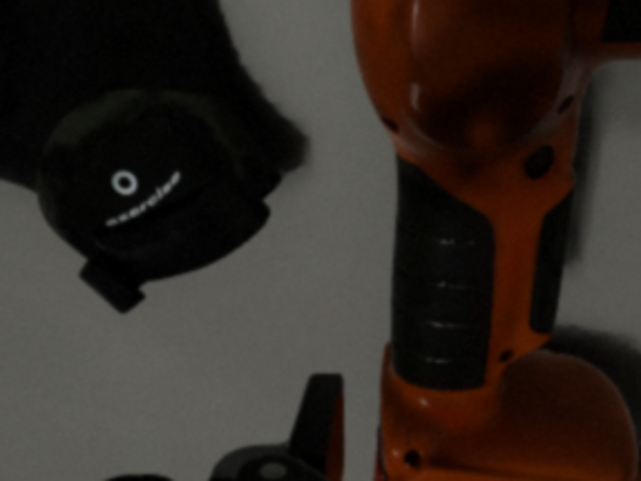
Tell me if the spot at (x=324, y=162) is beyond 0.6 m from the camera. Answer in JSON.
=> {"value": false}
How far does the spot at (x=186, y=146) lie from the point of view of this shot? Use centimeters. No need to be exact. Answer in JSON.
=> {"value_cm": 25}
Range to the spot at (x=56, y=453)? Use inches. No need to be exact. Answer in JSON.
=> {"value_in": 18}
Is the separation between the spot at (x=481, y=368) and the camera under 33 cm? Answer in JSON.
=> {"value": true}
